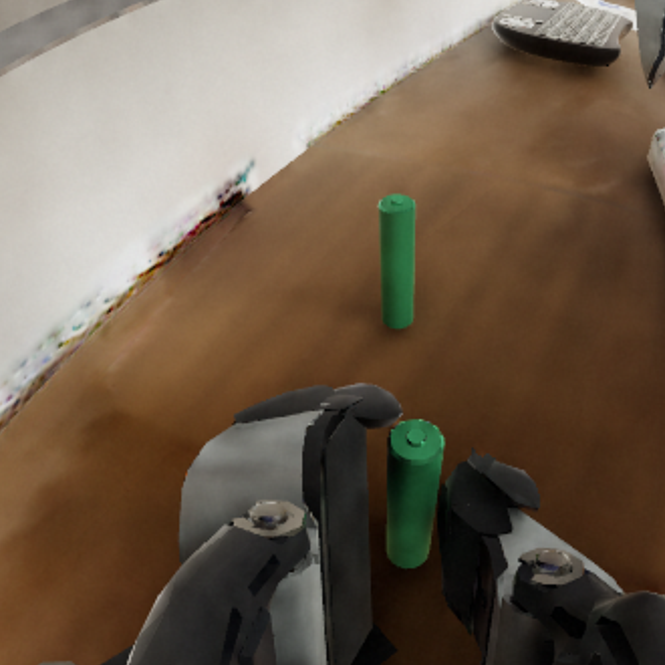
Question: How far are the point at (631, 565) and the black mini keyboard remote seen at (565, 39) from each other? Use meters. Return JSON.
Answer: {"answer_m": 0.356}

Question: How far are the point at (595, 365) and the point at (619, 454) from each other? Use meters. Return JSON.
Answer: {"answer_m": 0.033}

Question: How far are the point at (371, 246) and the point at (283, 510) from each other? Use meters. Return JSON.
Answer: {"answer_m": 0.161}

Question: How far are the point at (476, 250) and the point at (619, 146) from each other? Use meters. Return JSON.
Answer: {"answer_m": 0.133}

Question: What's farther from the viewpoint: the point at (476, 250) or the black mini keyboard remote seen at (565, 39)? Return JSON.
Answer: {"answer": "black mini keyboard remote seen at (565, 39)"}

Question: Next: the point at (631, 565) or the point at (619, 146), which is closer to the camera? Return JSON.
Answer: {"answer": "point at (631, 565)"}

